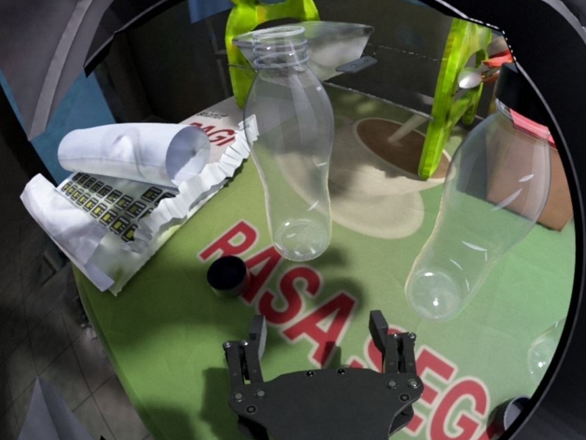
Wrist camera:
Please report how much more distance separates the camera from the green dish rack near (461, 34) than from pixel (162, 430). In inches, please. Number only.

1.7

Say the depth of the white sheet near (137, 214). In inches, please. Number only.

13.7

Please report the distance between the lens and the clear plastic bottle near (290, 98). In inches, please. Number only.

6.2

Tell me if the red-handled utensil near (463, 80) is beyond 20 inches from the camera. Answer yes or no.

No

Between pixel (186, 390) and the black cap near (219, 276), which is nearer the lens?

pixel (186, 390)

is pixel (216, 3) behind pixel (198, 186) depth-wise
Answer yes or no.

Yes

